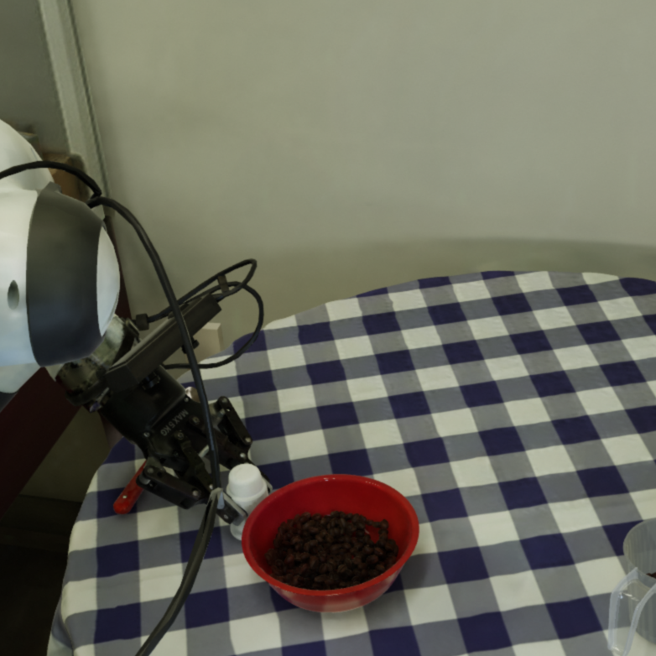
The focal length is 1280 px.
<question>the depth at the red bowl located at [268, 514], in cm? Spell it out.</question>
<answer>One hundred twenty-two centimetres.</answer>
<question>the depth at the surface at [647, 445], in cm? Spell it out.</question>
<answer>One hundred thirty-two centimetres.</answer>
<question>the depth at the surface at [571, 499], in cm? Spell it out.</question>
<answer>One hundred twenty-six centimetres.</answer>
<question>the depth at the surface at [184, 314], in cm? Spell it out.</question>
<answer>One hundred twenty-one centimetres.</answer>
